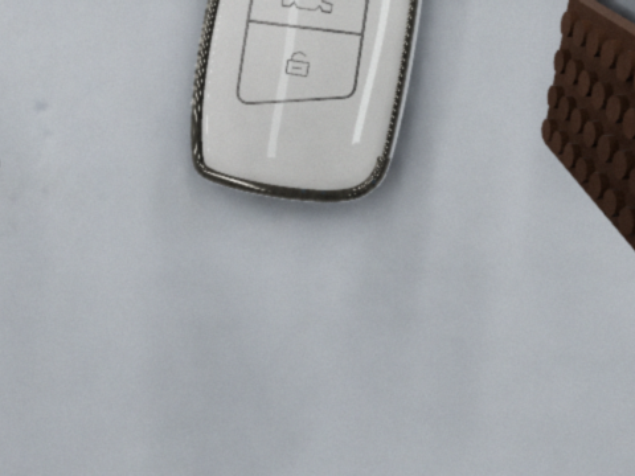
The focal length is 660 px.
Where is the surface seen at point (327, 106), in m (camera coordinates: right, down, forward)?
(0.002, -0.025, 0.125)

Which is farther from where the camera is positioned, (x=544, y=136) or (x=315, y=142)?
(x=315, y=142)

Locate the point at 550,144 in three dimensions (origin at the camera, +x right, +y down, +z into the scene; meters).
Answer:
(0.033, -0.013, 0.092)

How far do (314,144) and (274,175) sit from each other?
1.0 centimetres

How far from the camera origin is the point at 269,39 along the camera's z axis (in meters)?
0.12

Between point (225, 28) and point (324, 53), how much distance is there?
0.76 inches

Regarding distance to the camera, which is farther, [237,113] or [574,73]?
[237,113]

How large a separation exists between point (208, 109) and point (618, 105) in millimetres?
79

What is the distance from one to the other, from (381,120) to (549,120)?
0.04 meters

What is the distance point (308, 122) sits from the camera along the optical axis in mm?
127

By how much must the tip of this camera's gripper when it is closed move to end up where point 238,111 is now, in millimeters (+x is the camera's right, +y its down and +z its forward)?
(-8, 3, 29)

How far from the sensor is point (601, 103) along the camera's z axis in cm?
7.5

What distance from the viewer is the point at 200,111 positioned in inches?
5.08

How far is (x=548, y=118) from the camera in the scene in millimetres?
93

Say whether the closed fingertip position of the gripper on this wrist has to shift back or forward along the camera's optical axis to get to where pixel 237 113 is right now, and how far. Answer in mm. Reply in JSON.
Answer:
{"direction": "forward", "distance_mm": 29}

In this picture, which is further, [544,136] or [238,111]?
[238,111]

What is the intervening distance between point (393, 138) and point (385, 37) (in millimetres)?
19

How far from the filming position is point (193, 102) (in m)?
0.13

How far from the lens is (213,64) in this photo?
0.413ft

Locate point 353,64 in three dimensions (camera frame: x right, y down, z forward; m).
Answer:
(0.007, -0.032, 0.123)

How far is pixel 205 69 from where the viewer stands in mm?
126

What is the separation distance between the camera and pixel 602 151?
7.6 centimetres

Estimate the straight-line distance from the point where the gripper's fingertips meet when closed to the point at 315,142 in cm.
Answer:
3.2

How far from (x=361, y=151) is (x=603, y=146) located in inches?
2.33
